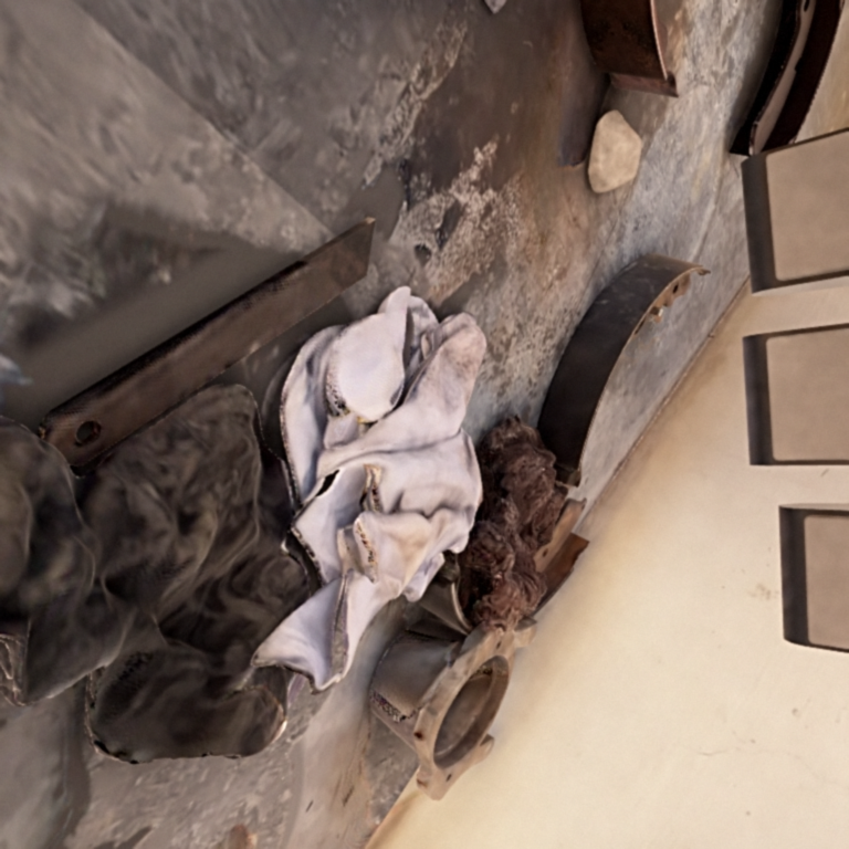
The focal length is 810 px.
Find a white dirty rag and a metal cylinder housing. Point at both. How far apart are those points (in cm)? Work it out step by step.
White dirty rag: pixel (389, 404), depth ~ 34.8 cm
Metal cylinder housing: pixel (436, 684), depth ~ 46.3 cm
Difference in the image plane ~ 15.8 cm
Depth difference = 46.3 - 34.8 = 11.5 cm
Straight-line distance = sqrt(difference in the image plane**2 + depth difference**2) = sqrt(15.8**2 + 11.5**2) = 19.5 cm
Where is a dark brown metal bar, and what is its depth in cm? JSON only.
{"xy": [320, 274], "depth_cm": 32.2}
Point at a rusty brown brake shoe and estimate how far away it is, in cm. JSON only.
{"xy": [631, 28], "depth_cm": 39.5}
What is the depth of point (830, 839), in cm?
49.6
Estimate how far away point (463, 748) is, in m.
0.507
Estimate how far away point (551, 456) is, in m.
0.495
